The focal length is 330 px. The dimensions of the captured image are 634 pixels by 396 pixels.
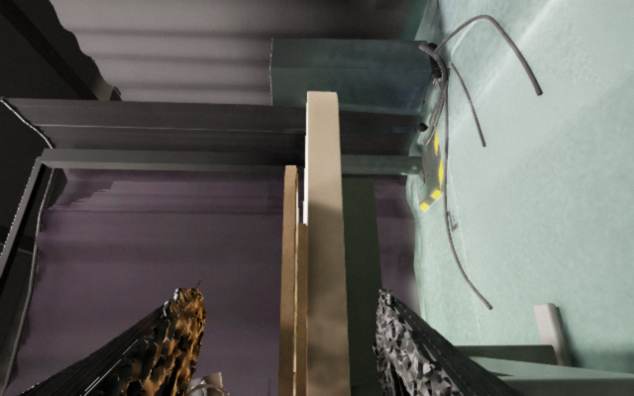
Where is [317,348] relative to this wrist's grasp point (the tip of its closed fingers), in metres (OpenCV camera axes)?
(0.008, 0.029, 0.034)

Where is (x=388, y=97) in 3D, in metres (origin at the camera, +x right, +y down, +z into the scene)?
(0.362, -0.506, 1.654)

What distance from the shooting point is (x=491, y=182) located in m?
1.179

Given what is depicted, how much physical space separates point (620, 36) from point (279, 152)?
59.23 inches

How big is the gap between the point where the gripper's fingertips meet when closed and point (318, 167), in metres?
0.083

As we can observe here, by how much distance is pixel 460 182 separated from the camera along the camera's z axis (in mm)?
1421

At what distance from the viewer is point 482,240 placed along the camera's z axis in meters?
1.232

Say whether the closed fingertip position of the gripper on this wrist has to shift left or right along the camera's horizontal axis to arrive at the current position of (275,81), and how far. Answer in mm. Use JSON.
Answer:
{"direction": "left", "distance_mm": 191}

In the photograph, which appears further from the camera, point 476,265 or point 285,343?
point 476,265

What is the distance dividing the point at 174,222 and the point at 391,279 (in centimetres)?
125.0

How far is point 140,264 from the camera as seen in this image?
1.809 metres

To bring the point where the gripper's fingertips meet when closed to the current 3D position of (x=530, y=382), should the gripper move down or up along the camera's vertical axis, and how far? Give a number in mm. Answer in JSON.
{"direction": "down", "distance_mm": 67}

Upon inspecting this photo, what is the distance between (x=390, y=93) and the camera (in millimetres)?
1640

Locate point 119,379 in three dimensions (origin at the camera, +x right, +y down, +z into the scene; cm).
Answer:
(-3.4, 3.1, 5.6)

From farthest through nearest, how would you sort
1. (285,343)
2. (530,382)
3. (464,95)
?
(464,95), (530,382), (285,343)

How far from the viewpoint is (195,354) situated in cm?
9.3

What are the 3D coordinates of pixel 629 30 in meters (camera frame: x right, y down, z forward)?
(0.650, -0.349, 0.683)

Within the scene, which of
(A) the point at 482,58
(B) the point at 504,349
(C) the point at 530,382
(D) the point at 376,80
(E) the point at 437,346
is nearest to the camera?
(E) the point at 437,346

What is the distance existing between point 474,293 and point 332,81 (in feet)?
3.701

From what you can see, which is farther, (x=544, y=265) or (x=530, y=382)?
(x=544, y=265)

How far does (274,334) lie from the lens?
1739 millimetres

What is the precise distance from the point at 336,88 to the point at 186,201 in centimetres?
108.0

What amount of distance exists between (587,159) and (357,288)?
866 millimetres

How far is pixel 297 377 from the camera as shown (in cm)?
13.1

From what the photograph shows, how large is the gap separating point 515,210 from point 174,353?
1172 mm

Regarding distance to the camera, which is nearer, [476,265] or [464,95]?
[476,265]

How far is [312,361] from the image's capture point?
13.1cm
